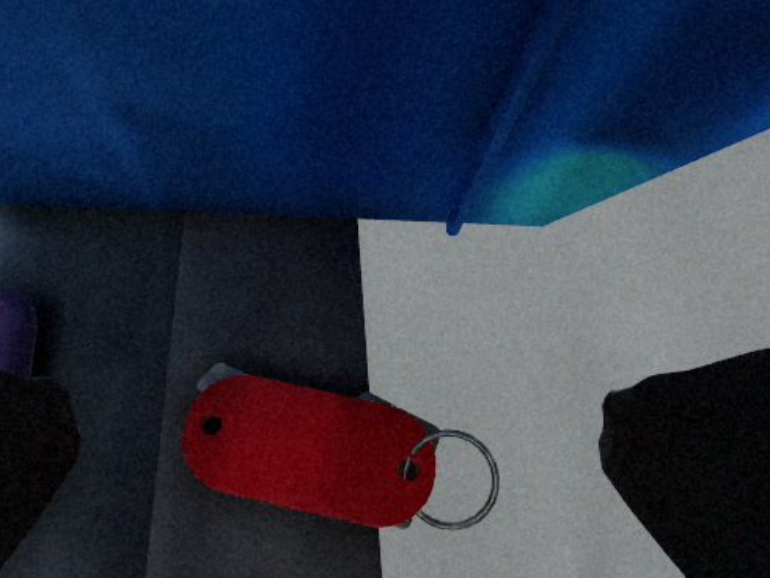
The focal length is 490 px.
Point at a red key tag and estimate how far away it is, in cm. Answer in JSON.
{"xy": [392, 475], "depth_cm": 9.0}
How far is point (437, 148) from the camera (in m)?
0.096
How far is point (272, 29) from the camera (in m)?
0.074
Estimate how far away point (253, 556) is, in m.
0.088
